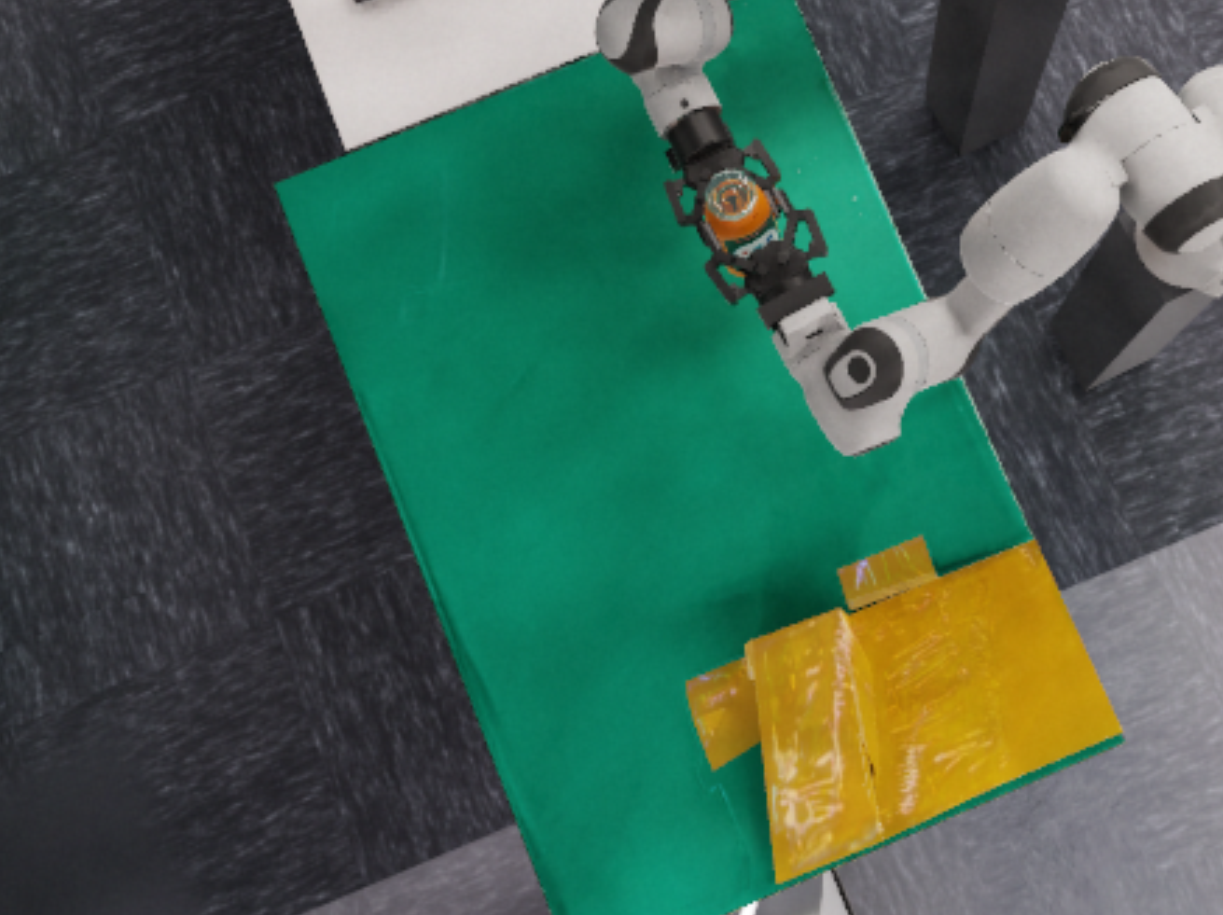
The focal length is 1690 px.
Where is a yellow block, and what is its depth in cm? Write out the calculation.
Pixel: (989, 684)
Endpoints: (761, 750), (1068, 610)
Apparent size = √((1068 - 761)² + (750 - 610)²) = 337 px
Physical size ≈ 45.2 cm
Depth = focal length · physical size / apparent size = 1690 · 45.2 / 337 = 226.7 cm
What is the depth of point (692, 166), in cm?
216.0
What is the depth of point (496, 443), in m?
2.355
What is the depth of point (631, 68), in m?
2.071
